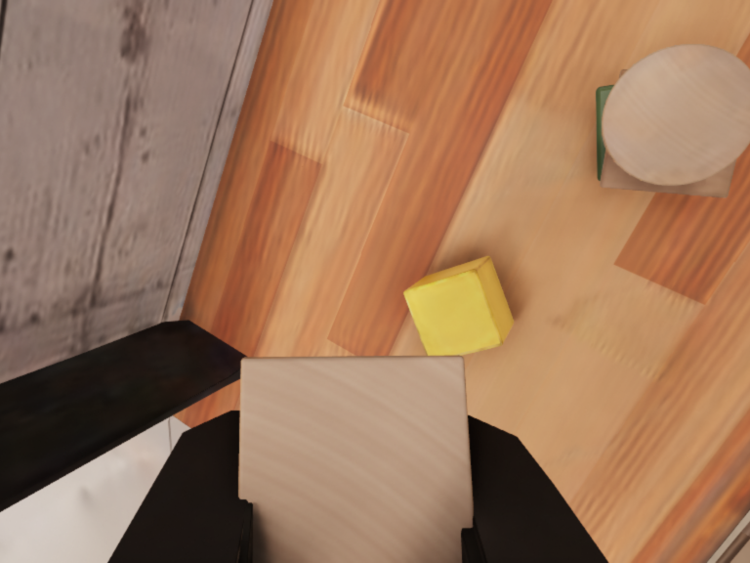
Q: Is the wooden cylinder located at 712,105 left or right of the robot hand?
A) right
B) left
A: A)
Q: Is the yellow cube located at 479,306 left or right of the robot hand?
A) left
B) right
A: B)
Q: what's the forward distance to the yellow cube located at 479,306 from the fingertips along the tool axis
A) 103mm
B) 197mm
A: A)
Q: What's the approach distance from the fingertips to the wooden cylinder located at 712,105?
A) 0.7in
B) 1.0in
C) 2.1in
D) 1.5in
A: C)
